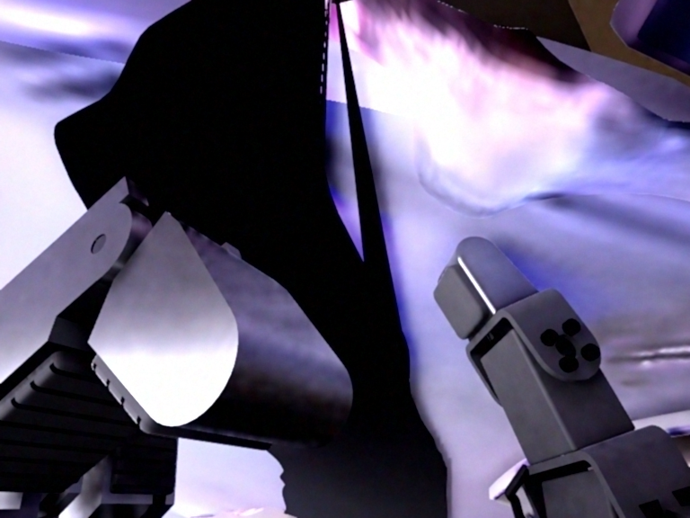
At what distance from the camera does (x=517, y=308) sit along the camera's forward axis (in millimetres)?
117

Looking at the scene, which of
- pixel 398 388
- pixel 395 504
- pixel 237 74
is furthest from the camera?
pixel 395 504

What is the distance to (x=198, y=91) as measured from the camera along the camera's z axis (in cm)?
12.0

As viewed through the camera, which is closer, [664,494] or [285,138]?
[664,494]

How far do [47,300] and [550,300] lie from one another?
0.110 meters

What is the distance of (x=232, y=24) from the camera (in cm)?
10.6

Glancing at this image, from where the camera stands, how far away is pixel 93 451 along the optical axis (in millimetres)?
72

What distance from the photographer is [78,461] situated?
0.236 feet

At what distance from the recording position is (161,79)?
0.119 m

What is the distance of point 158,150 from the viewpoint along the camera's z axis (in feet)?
0.449

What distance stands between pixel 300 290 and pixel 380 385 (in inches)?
2.70

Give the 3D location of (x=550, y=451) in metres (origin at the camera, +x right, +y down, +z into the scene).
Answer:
(0.051, 0.048, 0.112)

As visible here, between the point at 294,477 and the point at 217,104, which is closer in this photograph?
the point at 217,104

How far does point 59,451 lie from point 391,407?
17.4 centimetres

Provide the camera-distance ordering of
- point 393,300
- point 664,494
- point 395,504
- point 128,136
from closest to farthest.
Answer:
point 664,494 < point 128,136 < point 393,300 < point 395,504

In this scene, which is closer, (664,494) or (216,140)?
(664,494)

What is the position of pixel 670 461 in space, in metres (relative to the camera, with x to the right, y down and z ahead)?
(0.070, 0.044, 0.097)

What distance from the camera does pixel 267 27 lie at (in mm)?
105

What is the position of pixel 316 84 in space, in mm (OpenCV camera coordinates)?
(-7, -43, 113)

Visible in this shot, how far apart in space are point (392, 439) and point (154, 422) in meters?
0.223

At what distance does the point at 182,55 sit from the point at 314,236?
65mm

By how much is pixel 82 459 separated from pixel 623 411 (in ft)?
0.378

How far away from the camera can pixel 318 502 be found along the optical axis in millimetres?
355
